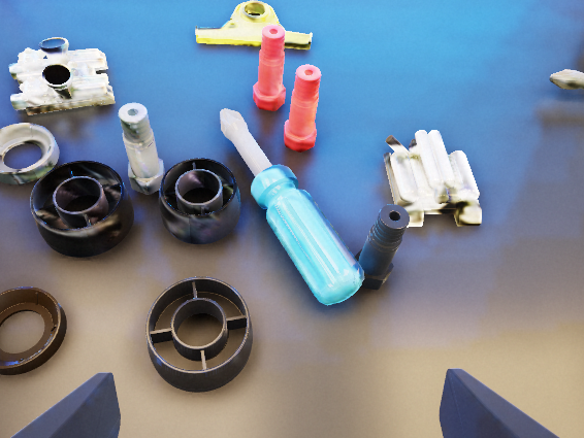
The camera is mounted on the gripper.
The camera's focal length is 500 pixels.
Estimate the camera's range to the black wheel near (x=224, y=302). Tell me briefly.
233 millimeters.

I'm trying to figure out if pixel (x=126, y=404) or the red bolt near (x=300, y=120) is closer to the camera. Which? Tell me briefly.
Closer: pixel (x=126, y=404)

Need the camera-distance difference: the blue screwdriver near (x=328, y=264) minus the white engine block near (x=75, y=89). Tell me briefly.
Close to -69 millimeters.

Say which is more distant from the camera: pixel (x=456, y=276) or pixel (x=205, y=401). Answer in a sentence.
Pixel (x=456, y=276) is further.

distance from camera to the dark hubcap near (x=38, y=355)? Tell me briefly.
Maybe 213 millimeters.

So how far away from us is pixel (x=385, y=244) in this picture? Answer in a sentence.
It's roughly 225 millimeters from the lens.

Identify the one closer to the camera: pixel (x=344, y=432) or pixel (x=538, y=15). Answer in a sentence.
I'd say pixel (x=344, y=432).

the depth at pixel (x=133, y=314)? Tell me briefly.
Approximately 236 millimeters.

